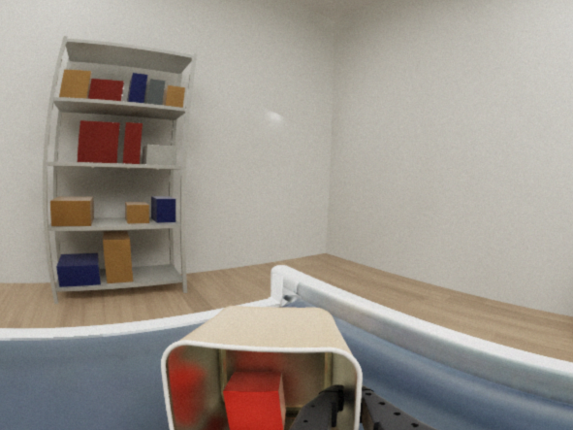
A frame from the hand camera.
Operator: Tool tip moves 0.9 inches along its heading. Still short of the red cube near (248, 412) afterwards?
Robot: No.
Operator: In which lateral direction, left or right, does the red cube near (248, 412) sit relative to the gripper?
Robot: Left.
